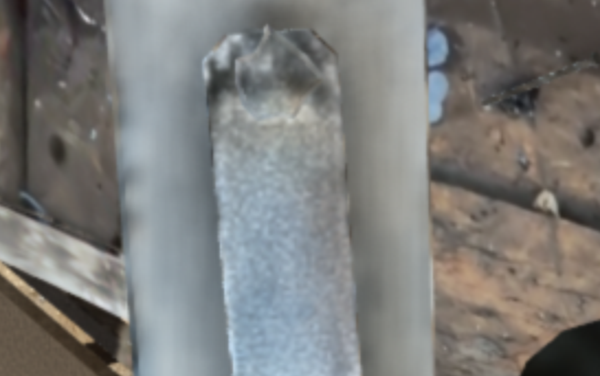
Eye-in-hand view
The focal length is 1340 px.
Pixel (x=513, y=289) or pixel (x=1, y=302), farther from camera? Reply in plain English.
It would be pixel (x=1, y=302).
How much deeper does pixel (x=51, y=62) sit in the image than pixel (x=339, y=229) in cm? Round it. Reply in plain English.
I'd say 43 cm.
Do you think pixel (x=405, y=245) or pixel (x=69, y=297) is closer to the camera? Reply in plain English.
It looks like pixel (x=405, y=245) is nearer.
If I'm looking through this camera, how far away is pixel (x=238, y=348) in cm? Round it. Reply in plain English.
It's roughly 15 cm from the lens.
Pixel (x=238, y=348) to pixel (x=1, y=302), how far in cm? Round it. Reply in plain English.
Looks like 108 cm.
